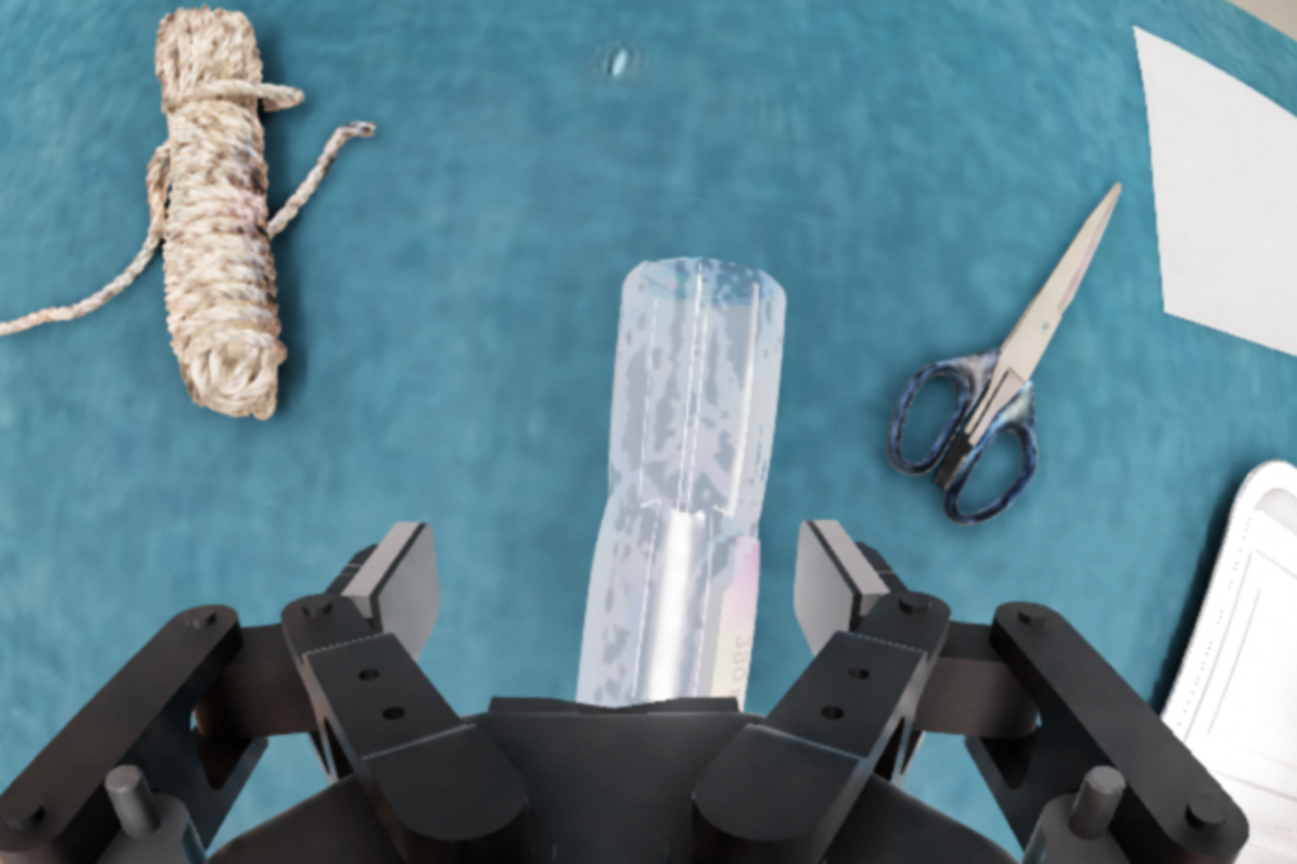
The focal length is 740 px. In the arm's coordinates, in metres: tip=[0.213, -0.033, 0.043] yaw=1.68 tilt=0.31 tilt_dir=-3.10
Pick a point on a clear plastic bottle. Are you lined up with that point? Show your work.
Clear plastic bottle: at (655, 613)
Where the gripper would land: (613, 535)
Offset right in the image ≈ 0.012 m
Offset up in the image ≈ -0.021 m
Image right, in the arm's axes = (cos(yaw), sin(yaw)) = (cos(1.68), sin(1.68)) = (-0.109, 0.994)
Image up, in the arm's axes = (-sin(yaw), cos(yaw)) = (-0.994, -0.109)
Move = offset right · image right + offset up · image up = 0.012 · (-0.109, 0.994) + (-0.021) · (-0.994, -0.109) = (0.020, 0.014) m
Target = tip + move = (0.213, -0.033) + (0.020, 0.014) = (0.233, -0.019) m
Length of the move = √(0.020² + 0.014²) = 0.024 m
Lined up (within 0.02 m)? 0.024 ≥ 0.02, so no
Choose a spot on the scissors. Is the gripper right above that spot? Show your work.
Scissors: at (1018, 419)
Where the gripper would land: (613, 535)
Offset right in the image ≈ 0.158 m
Offset up in the image ≈ 0.039 m
Image right, in the arm's axes = (cos(yaw), sin(yaw)) = (cos(1.68), sin(1.68)) = (-0.109, 0.994)
Image up, in the arm's axes = (-sin(yaw), cos(yaw)) = (-0.994, -0.109)
Move = offset right · image right + offset up · image up = 0.158 · (-0.109, 0.994) + 0.039 · (-0.994, -0.109) = (-0.056, 0.153) m
Target = tip + move = (0.213, -0.033) + (-0.056, 0.153) = (0.157, 0.120) m
Length of the move = √((-0.056)² + 0.153²) = 0.163 m
Lined up (within 0.02 m)? 0.163 ≥ 0.02, so no
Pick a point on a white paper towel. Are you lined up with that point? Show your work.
White paper towel: at (1272, 243)
Where the gripper would land: (613, 535)
Offset right in the image ≈ 0.351 m
Offset up in the image ≈ 0.135 m
Image right, in the arm's axes = (cos(yaw), sin(yaw)) = (cos(1.68), sin(1.68)) = (-0.109, 0.994)
Image up, in the arm's axes = (-sin(yaw), cos(yaw)) = (-0.994, -0.109)
Move = offset right · image right + offset up · image up = 0.351 · (-0.109, 0.994) + 0.135 · (-0.994, -0.109) = (-0.172, 0.334) m
Target = tip + move = (0.213, -0.033) + (-0.172, 0.334) = (0.041, 0.301) m
Length of the move = √((-0.172)² + 0.334²) = 0.376 m
Lined up (within 0.02 m)? 0.376 ≥ 0.02, so no
